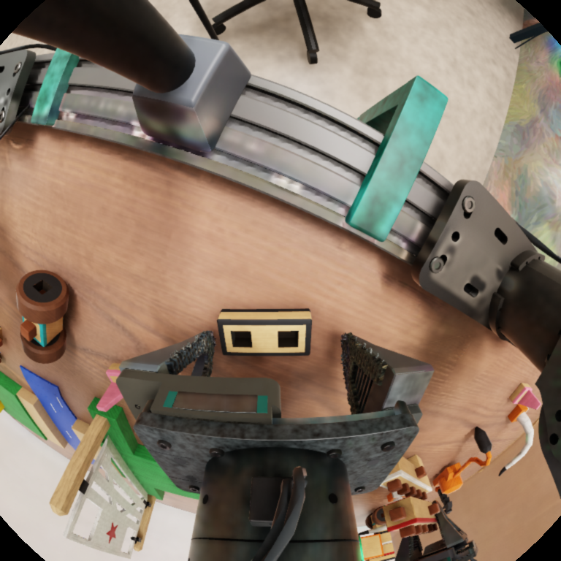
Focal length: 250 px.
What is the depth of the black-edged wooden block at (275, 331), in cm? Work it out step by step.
Real size ~ 6.3 cm
Edge pixels: (218, 331), (310, 331)
Size in the image = 310 - 218 = 92 px
Distance = focal length * real size / size in the image = 250 * 6.3 / 92 = 17.1 cm
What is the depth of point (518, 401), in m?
0.229
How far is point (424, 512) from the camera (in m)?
0.156
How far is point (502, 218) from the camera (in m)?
0.107
